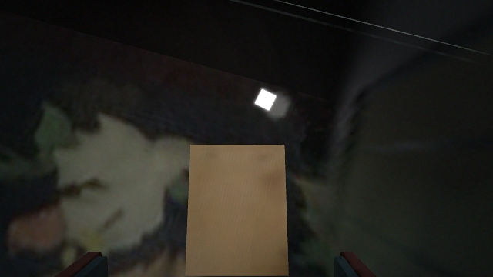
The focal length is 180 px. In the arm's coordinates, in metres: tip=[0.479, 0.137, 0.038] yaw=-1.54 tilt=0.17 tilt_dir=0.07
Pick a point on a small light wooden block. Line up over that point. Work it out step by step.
Small light wooden block: at (232, 211)
Where the gripper would land: (232, 224)
Error right in the picture ≈ -0.001 m
Error up in the picture ≈ 0.008 m
Picture right, in the arm's axes = (cos(yaw), sin(yaw)) = (cos(-1.54), sin(-1.54)) = (0.031, -1.000)
Picture up, in the arm's axes = (-sin(yaw), cos(yaw)) = (1.000, 0.031)
Move = error right × picture right + error up × picture up = -0.001 × (0.031, -1.000) + 0.008 × (1.000, 0.031) = (0.008, 0.001) m
Goal = tip + move = (0.479, 0.137) + (0.008, 0.001) = (0.487, 0.138) m
Distance to move = √(0.008² + 0.001²) = 0.008 m
Lined up before moving (within 0.02 m)? 0.008 < 0.02, so yes
